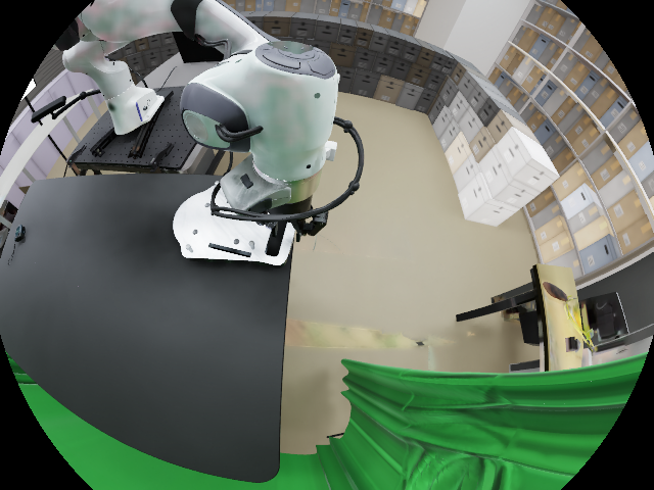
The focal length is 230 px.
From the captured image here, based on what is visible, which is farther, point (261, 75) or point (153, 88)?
point (153, 88)

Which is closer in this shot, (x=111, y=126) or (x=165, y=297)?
(x=165, y=297)

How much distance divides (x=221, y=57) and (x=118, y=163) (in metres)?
0.770

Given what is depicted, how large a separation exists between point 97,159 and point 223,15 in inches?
28.95

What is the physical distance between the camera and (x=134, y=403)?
0.282 metres

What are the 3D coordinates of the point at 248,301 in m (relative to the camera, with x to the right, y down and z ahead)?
(-0.152, 0.110, 0.427)

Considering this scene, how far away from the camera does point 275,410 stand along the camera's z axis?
1.140 ft

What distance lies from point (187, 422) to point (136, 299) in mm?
275

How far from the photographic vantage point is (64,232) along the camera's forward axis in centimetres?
37.8

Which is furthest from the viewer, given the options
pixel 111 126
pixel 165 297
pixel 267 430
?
pixel 111 126

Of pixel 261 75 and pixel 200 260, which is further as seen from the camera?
pixel 200 260

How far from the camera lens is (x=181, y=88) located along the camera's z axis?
2.270ft

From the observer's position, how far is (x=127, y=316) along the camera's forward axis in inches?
13.99

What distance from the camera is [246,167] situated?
10.32 inches

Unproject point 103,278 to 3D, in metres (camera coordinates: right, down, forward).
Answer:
(-0.532, 0.079, 0.371)

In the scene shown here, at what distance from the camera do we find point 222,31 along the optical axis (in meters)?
0.190

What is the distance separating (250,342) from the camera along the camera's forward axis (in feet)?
1.297

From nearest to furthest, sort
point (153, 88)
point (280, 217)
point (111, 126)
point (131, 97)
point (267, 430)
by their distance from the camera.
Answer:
point (280, 217) → point (267, 430) → point (131, 97) → point (111, 126) → point (153, 88)

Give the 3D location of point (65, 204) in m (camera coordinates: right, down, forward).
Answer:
(-0.857, -0.133, 0.408)

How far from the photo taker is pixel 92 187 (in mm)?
452

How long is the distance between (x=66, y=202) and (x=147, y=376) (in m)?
0.646

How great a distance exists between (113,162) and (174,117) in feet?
0.857

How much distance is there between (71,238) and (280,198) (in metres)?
0.692
